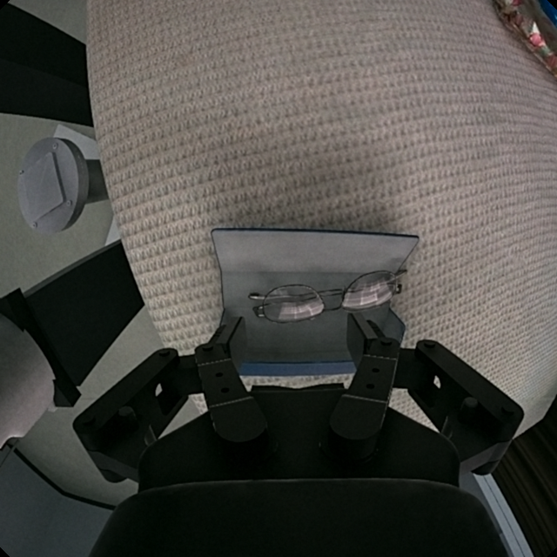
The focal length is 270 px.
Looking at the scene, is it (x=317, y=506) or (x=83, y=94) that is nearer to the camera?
(x=317, y=506)

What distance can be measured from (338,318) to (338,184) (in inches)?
4.65

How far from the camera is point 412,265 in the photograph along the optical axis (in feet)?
0.740

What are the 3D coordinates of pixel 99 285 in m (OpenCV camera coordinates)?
(-0.300, 0.011, 0.379)

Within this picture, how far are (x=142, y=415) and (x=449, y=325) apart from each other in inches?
11.73

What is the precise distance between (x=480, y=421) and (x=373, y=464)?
0.040 metres

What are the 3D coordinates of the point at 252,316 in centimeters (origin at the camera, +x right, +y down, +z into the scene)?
(-2.3, 3.4, 23.4)

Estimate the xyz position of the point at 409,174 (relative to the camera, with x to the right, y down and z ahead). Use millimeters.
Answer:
(111, -88, 196)

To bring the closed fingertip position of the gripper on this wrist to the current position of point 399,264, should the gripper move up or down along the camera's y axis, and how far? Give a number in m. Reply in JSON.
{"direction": "up", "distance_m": 0.043}

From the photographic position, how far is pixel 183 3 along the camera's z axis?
131mm

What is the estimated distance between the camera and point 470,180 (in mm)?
197

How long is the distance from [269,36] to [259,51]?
17 millimetres

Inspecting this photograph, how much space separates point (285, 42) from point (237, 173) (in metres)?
0.120

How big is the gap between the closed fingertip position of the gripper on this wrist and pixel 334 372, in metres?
0.098

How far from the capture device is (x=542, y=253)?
226mm

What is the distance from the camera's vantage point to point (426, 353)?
0.298 feet

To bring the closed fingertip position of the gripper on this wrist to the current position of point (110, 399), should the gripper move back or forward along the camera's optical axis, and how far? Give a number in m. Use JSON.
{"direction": "back", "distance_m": 0.080}

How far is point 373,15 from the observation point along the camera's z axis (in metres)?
0.140

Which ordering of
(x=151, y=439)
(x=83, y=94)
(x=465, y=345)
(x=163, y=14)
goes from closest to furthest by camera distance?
1. (x=151, y=439)
2. (x=163, y=14)
3. (x=465, y=345)
4. (x=83, y=94)

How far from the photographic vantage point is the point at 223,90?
0.168 m

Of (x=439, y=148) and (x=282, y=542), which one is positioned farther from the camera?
(x=439, y=148)

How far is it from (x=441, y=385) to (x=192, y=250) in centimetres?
19.8

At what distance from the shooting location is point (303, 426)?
0.063m

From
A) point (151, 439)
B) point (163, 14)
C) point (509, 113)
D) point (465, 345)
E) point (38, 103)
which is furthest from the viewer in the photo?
point (38, 103)

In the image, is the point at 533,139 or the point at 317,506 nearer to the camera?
the point at 317,506

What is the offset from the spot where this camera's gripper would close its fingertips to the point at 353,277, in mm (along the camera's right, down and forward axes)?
(55, -32, 74)

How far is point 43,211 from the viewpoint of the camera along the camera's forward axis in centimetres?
37.8
